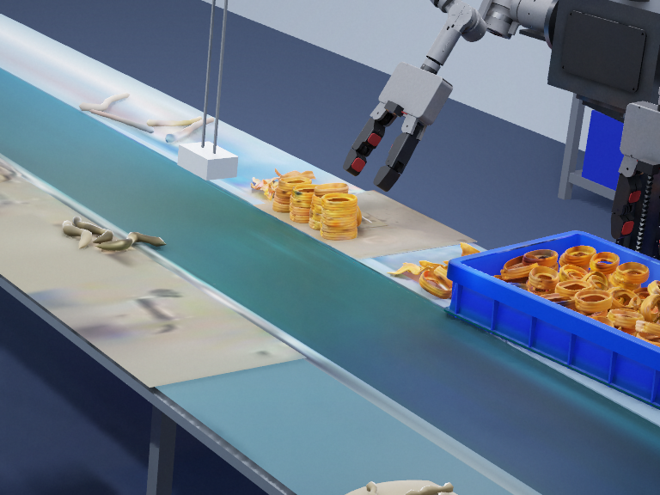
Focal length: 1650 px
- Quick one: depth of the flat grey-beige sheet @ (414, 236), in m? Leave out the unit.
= 4.0
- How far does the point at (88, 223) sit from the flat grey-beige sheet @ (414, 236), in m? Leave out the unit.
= 0.8
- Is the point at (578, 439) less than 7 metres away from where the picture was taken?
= yep
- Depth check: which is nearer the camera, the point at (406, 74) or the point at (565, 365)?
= point at (565, 365)
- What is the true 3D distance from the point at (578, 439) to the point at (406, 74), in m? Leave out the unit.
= 1.3
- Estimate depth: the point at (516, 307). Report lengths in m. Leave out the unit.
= 3.3
